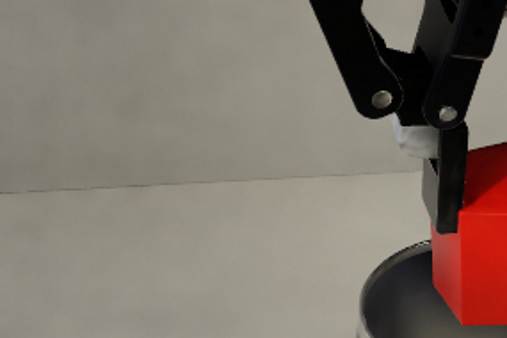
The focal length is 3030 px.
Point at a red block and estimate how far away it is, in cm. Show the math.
Location: (490, 239)
Edge pixels: (496, 144), (504, 325)
Apparent size = √((504 - 496)² + (325 - 144)²) = 181 px
Physical size ≈ 5.3 cm
Distance = focal length · physical size / apparent size = 3030 · 5.3 / 181 = 88.7 cm
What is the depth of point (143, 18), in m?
1.106
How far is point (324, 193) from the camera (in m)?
1.158
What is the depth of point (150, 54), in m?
1.116
